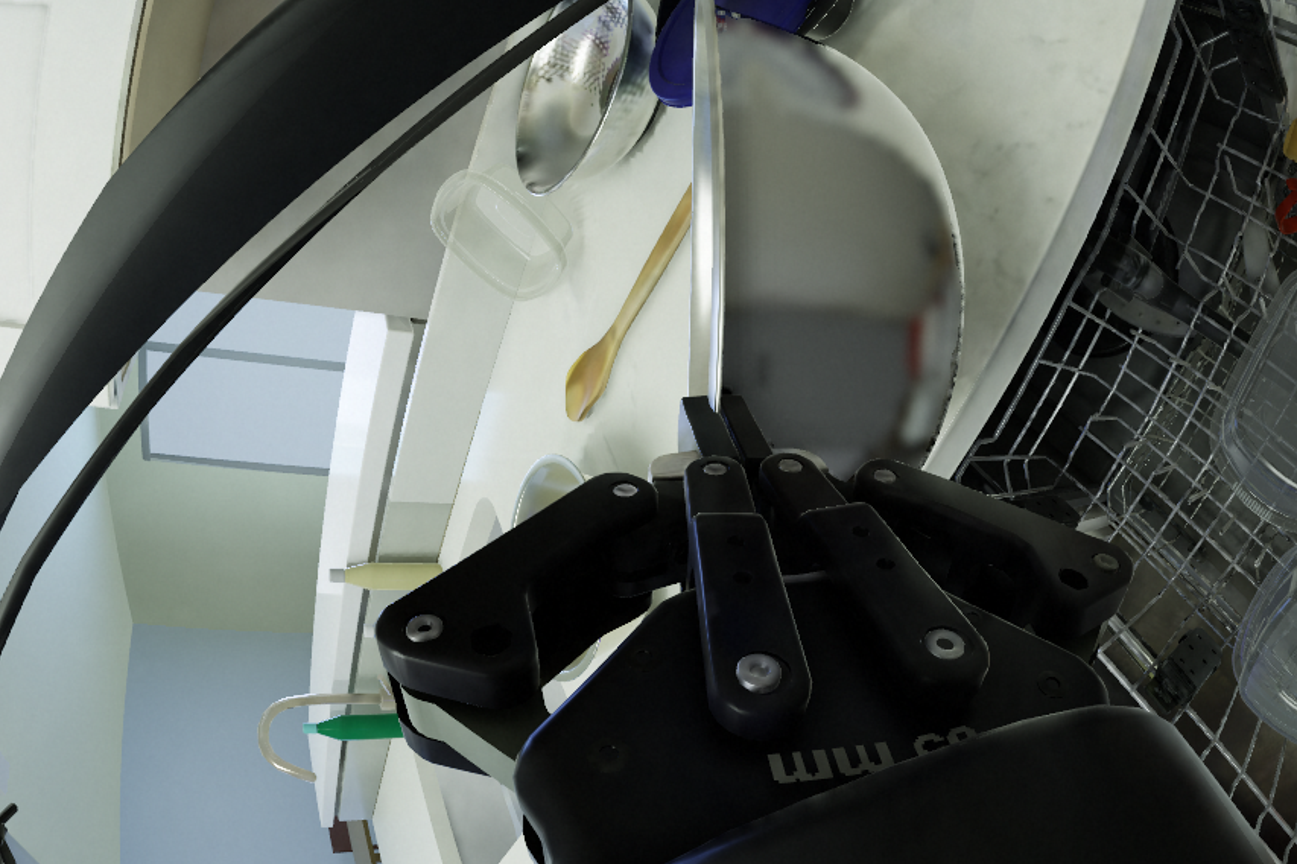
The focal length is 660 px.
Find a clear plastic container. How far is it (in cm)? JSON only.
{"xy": [502, 242], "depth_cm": 83.8}
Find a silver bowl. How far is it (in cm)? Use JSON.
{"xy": [873, 251], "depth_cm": 17.2}
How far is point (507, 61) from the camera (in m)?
0.076
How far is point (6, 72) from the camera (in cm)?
30.8
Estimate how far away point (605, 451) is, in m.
0.648
